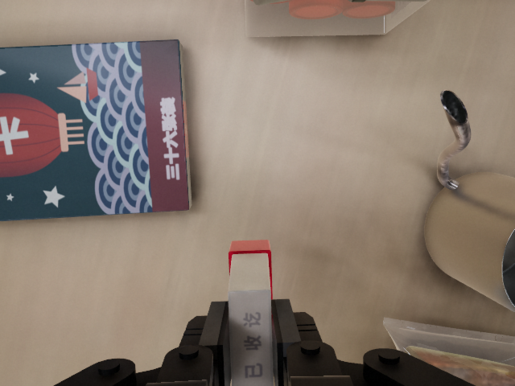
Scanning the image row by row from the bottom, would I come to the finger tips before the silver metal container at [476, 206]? Yes.
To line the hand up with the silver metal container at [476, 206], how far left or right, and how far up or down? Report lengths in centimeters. That's 11.8 cm to the right and 3.2 cm up.
